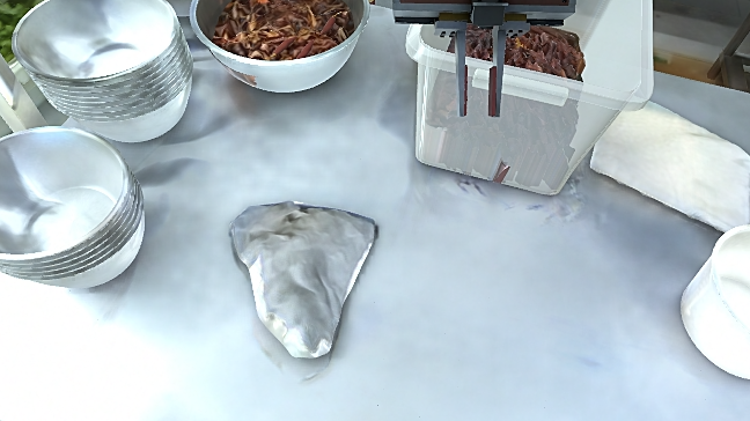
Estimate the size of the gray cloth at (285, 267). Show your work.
Real span ≈ 13.3 cm
Edges: (236, 248), (348, 293)
Span in pixels = √((348 - 236)² + (293 - 248)²) = 121 px
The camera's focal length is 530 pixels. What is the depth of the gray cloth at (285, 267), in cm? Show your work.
Distance = focal length · real span / span in pixels = 530 · 13.3 / 121 = 58.3 cm
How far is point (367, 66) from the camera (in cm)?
79.3
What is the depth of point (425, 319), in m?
0.55
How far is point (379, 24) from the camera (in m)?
0.86
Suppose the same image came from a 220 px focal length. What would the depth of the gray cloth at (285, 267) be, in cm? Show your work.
Distance = focal length · real span / span in pixels = 220 · 13.3 / 121 = 24.2 cm
